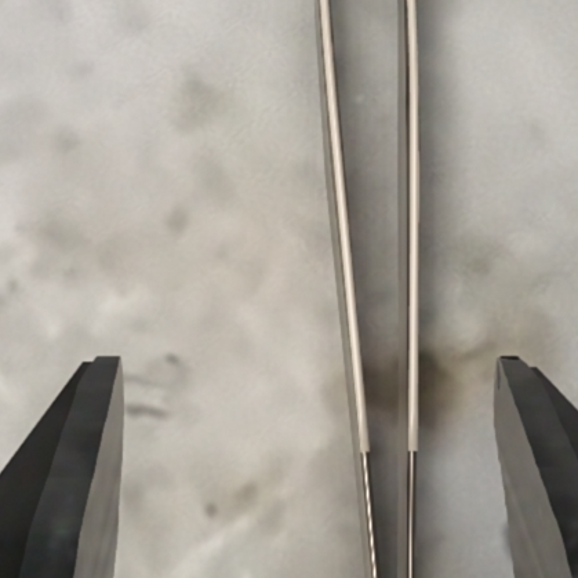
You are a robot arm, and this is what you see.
Prompt: Which object, point (529, 486) or point (404, 62), has more distance to the camera?
Response: point (404, 62)

Prompt: How far back from point (552, 466) is point (346, 279) along the optical axis, in cm? Digits only.
Response: 6.3

Prompt: Point (101, 519) is how far from the camera, in cm? Digits only.
Response: 10.6

Prompt: Give me the range from the camera to point (530, 374). In cm, please. Digits only.
Response: 12.1

Prompt: What is the Euclidean distance between point (346, 279) and point (529, 486), in cm? Digits only.
Response: 6.3

Prompt: What's the spatial distance between point (57, 447) and point (530, 374), in cm? Digits only.
Response: 4.5

